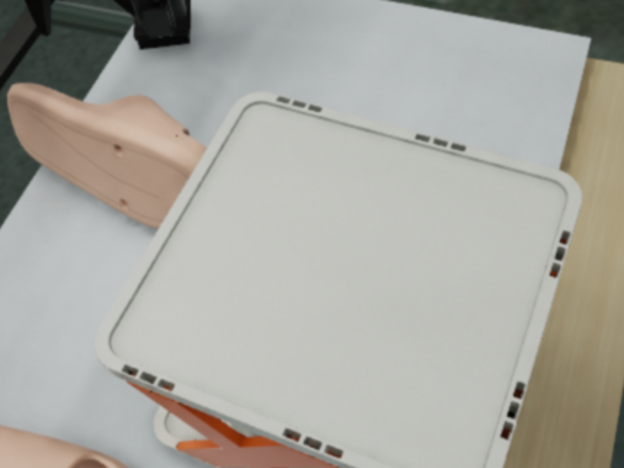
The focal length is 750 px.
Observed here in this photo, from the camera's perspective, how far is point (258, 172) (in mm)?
541

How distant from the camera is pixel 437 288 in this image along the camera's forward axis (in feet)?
1.585

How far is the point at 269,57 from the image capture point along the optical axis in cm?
84.9

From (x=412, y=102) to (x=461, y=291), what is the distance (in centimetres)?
36.2

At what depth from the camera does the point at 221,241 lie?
1.678ft

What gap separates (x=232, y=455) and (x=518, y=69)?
1.694 feet

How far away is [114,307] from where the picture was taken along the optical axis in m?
0.486

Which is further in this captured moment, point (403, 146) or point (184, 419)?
point (403, 146)

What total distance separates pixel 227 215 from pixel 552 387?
0.320m

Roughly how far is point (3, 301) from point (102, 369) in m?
0.128

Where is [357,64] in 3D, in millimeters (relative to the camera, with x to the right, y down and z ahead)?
(48, -184, 834)

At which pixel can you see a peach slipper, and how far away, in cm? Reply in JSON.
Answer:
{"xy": [79, 137], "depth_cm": 69.9}

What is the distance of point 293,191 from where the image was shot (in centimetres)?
53.0

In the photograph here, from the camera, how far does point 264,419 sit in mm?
439

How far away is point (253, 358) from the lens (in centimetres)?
46.4

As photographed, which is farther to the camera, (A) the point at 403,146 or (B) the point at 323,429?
(A) the point at 403,146

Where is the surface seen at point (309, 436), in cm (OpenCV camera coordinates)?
(-0.2, 11.7, 43.2)

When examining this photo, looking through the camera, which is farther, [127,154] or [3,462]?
[127,154]
